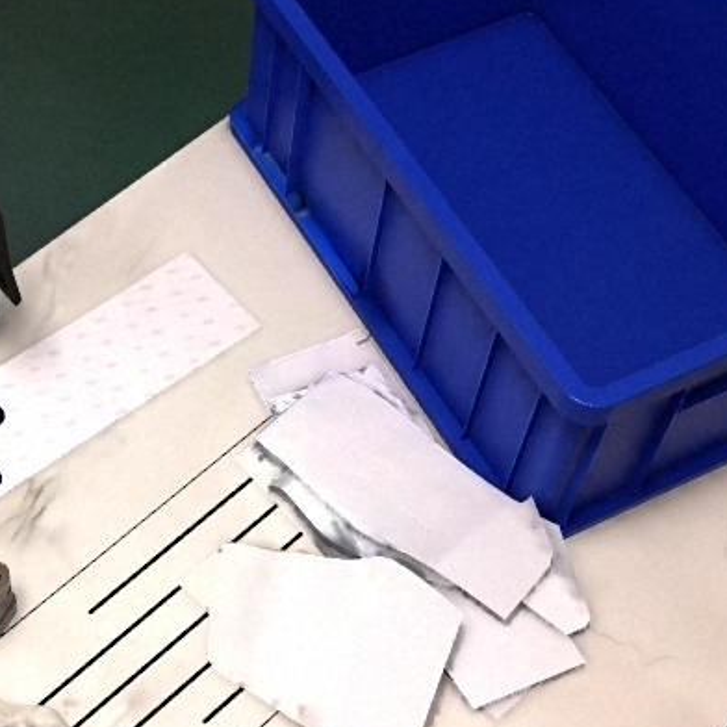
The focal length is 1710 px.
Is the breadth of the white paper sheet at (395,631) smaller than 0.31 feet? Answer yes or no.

No.

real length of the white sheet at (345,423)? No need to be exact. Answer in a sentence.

The span of the white sheet at (345,423) along its longest direction is 1 foot.

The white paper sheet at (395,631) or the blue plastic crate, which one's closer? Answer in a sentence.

Of the blue plastic crate and the white paper sheet at (395,631), the shallower in depth is the white paper sheet.

